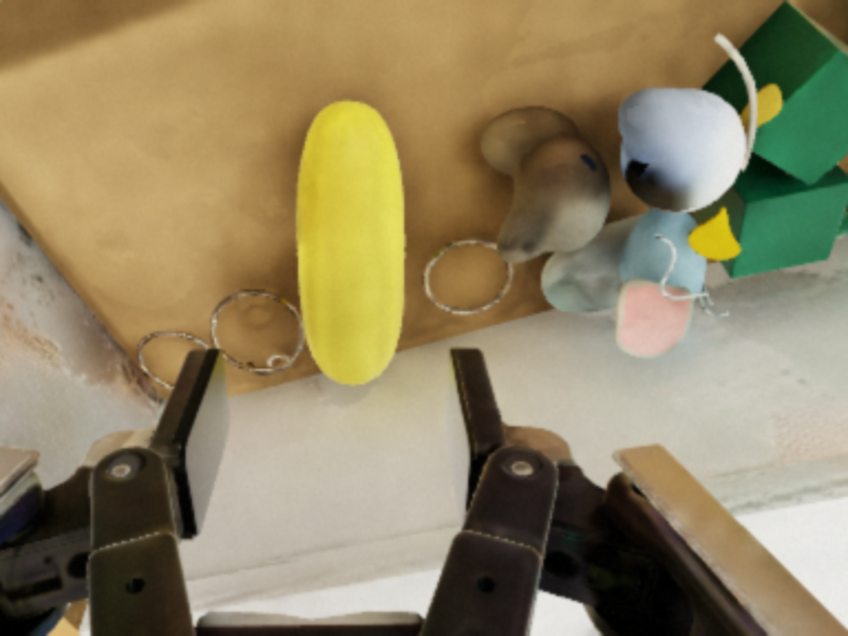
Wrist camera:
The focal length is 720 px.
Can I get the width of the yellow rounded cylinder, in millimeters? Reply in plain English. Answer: 30 mm or so.
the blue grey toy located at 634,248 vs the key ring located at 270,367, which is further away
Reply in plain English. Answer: The key ring.
